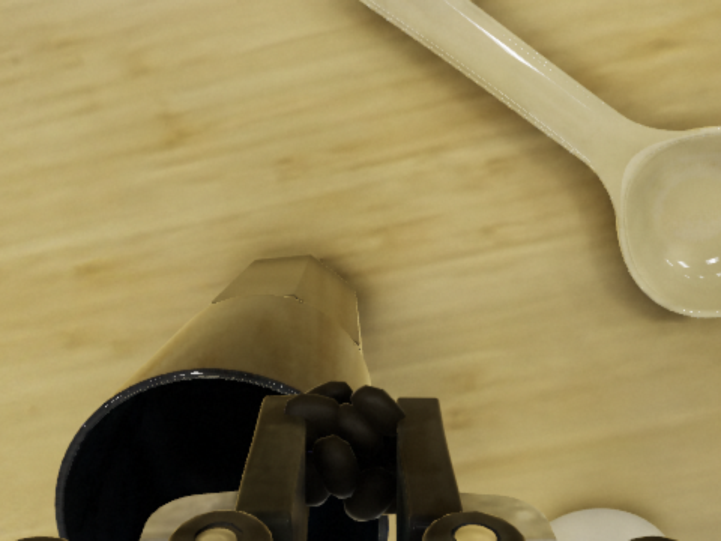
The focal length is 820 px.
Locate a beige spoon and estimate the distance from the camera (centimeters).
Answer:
(684, 206), 28.8 centimeters

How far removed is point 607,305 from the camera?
0.998 feet

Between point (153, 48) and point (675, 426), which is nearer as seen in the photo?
point (153, 48)

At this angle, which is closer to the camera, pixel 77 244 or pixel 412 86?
pixel 412 86

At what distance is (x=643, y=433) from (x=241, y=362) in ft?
0.657

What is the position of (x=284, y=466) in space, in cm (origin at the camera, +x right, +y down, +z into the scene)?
(-1.0, 2.7, 11.3)

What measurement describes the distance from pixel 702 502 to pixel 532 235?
134 millimetres

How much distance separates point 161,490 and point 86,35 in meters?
0.157

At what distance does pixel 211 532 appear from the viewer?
0.093 metres

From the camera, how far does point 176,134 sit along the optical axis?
0.956ft

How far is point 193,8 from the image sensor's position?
27.8 centimetres

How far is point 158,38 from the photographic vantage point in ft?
0.923

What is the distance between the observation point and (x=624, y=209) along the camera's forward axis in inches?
10.62

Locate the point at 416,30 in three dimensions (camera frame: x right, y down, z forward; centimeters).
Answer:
(1.8, -7.6, 26.0)

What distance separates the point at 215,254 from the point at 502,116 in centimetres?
11.6

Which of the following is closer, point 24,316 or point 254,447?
point 254,447

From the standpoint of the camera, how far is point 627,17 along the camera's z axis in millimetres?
273

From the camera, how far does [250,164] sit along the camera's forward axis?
0.294m
